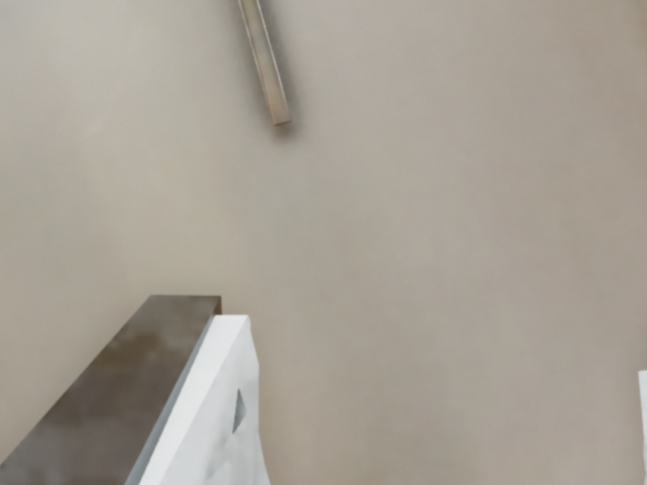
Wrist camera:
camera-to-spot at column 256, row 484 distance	7 cm
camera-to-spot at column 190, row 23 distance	14 cm
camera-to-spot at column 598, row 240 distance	13 cm
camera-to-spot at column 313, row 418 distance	12 cm
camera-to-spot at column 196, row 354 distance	6 cm
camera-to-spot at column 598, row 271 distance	13 cm
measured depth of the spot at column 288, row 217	13 cm
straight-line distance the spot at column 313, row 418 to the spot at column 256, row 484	6 cm
